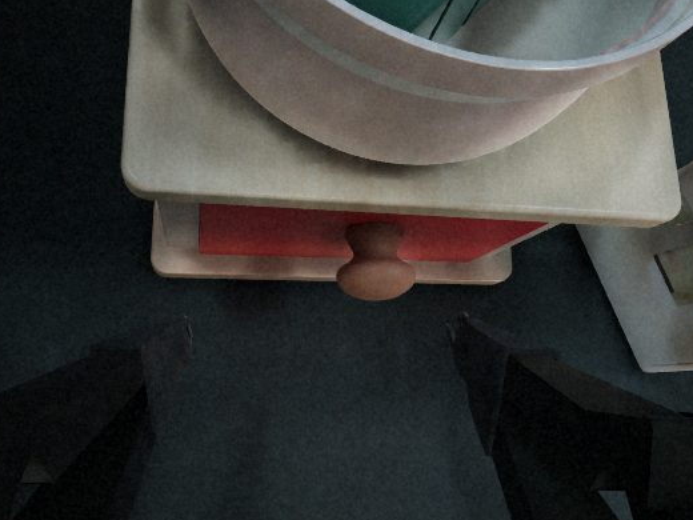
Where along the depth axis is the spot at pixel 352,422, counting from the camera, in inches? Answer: 9.7
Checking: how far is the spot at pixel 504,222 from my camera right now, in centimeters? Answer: 20.0
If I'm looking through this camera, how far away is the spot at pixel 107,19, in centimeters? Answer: 25.8
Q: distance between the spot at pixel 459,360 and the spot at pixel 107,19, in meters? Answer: 0.214
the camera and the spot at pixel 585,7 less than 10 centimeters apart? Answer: nope
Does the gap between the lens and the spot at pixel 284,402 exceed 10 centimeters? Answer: yep
